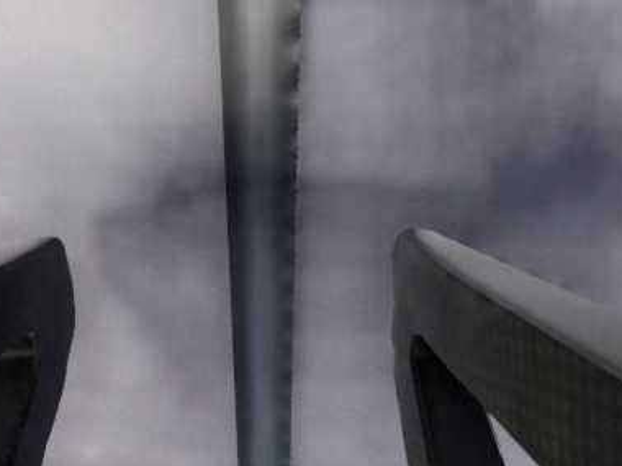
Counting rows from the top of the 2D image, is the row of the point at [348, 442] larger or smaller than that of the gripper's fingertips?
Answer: larger
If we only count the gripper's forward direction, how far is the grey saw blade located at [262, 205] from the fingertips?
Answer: 0.9 cm
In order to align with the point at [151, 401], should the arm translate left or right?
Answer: left
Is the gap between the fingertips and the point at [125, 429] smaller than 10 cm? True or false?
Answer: true
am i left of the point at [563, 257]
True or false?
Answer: true
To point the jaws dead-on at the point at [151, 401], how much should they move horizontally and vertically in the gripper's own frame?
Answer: 1.6 cm to the left, 3.7 cm down
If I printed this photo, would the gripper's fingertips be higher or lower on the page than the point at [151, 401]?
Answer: higher
